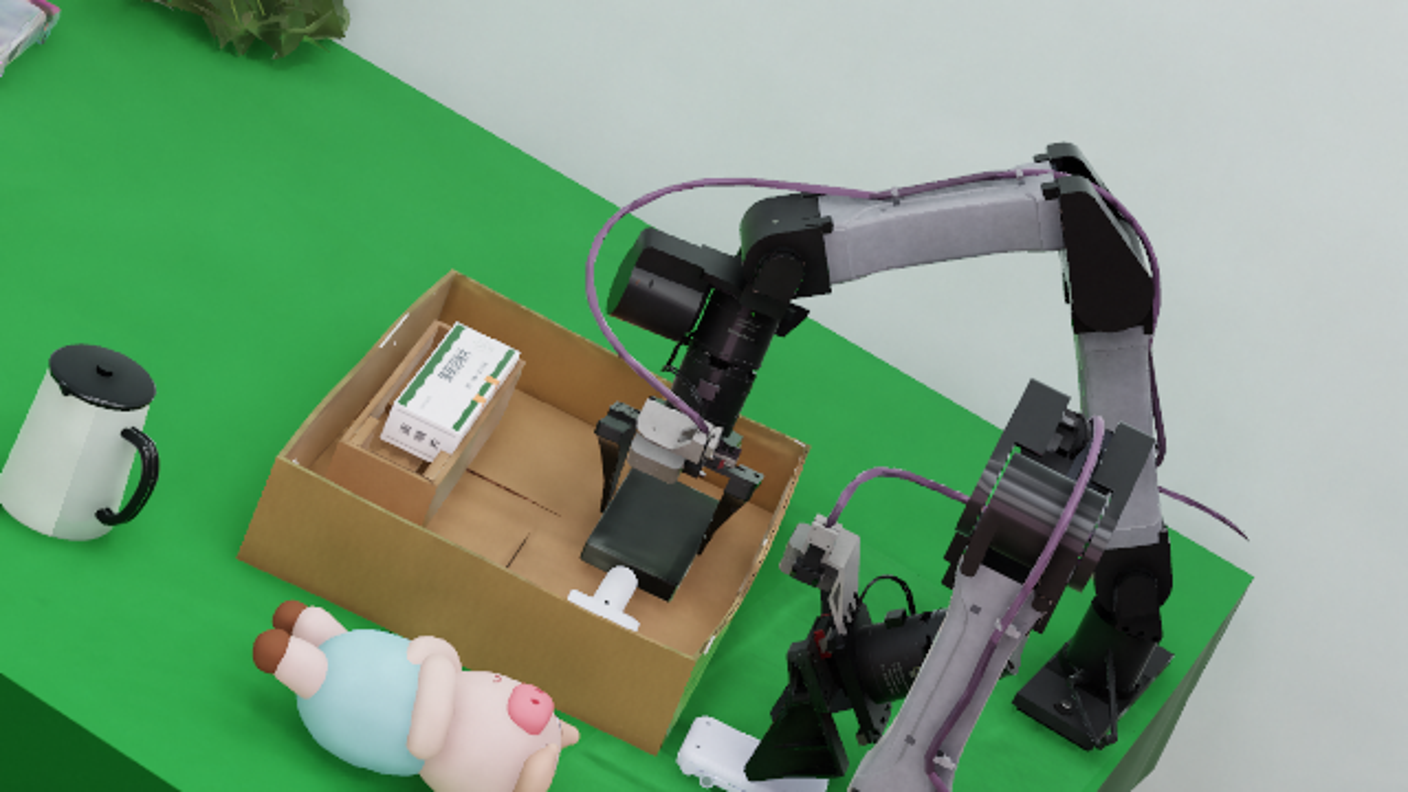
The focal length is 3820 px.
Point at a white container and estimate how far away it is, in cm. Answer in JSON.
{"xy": [64, 452], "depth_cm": 267.8}
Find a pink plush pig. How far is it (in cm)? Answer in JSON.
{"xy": [388, 694], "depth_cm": 255.7}
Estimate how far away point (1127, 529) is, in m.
3.002
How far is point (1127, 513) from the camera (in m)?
2.999
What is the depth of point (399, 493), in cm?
285.0
